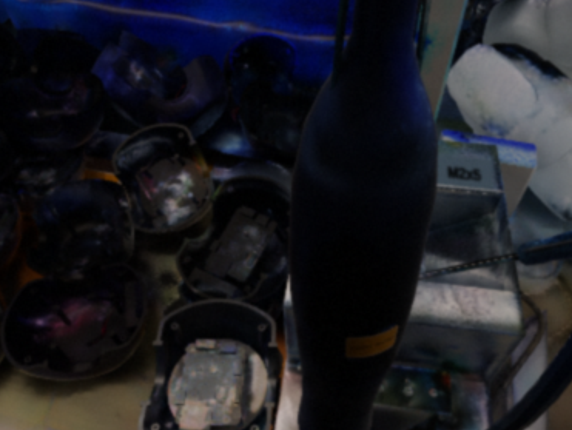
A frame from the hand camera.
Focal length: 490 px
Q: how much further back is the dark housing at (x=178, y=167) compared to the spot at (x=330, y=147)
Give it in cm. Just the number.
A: 38.3
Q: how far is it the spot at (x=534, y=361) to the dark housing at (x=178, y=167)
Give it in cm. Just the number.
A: 35.9
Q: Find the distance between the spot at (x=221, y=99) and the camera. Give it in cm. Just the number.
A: 50.4
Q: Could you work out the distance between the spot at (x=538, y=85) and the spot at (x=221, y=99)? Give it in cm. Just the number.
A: 29.4
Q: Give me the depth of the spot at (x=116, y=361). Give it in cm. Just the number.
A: 36.3
